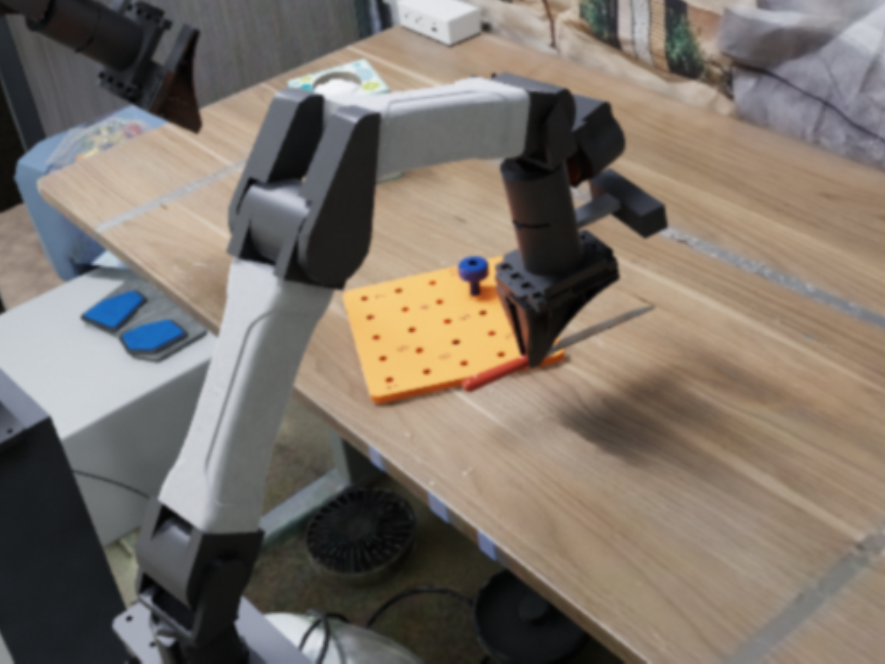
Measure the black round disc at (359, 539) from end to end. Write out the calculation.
Physical size ≈ 20.3 cm
Edges: (312, 563), (414, 512)
Apparent size = √((414 − 312)² + (563 − 512)²) = 114 px
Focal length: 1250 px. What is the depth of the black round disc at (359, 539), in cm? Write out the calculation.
Depth = focal length × physical size / apparent size = 1250 × 20.3 / 114 = 222.6 cm
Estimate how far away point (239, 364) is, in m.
0.90
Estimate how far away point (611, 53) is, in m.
1.79
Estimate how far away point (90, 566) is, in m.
1.44
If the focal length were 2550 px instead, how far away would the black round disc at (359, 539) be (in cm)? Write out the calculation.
Depth = focal length × physical size / apparent size = 2550 × 20.3 / 114 = 454.1 cm
